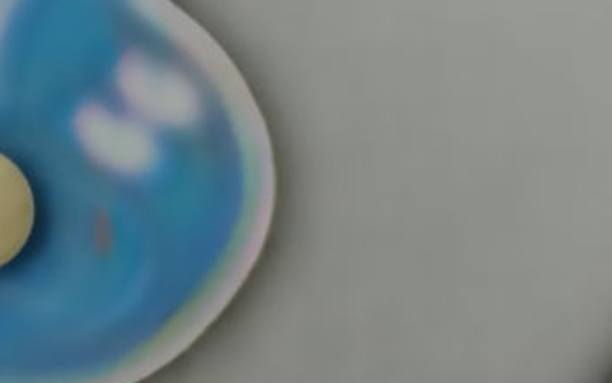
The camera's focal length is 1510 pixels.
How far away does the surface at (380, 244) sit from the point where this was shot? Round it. approximately 16 centimeters
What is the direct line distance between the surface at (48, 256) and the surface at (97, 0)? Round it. approximately 3 centimeters
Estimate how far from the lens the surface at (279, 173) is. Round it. approximately 16 centimeters
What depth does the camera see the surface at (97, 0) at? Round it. approximately 15 centimeters
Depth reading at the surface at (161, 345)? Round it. approximately 15 centimeters
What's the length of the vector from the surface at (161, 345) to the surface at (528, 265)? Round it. approximately 4 centimeters
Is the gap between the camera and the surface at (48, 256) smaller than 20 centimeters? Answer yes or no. yes
